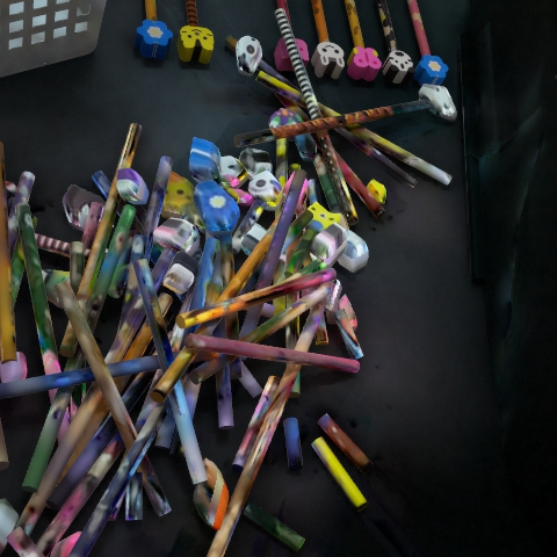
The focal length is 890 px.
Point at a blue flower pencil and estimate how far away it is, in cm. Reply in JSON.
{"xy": [223, 205], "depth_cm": 49.6}
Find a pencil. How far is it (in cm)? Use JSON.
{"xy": [78, 421], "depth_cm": 43.1}
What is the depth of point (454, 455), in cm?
50.6
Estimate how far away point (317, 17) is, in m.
0.648
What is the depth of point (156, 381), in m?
0.457
